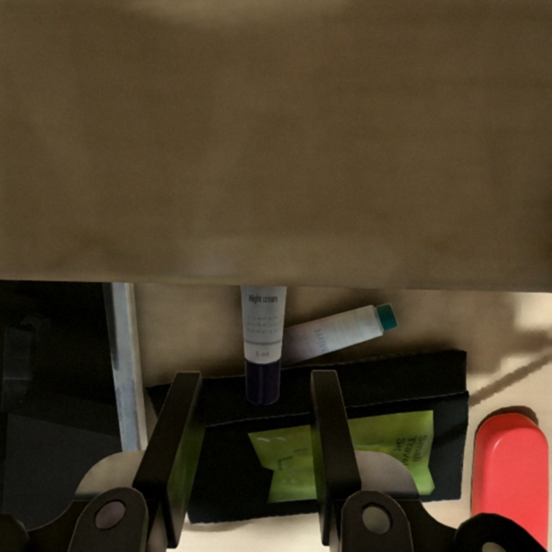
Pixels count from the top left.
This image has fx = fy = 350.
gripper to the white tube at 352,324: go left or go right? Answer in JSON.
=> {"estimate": "right"}
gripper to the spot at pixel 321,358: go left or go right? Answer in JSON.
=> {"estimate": "right"}
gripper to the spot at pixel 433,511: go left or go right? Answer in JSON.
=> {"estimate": "right"}
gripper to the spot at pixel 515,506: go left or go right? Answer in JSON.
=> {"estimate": "right"}
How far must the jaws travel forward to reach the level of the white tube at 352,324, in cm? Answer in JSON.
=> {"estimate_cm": 6.0}
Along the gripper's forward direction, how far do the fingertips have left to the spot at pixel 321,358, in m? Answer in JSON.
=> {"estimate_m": 0.073}
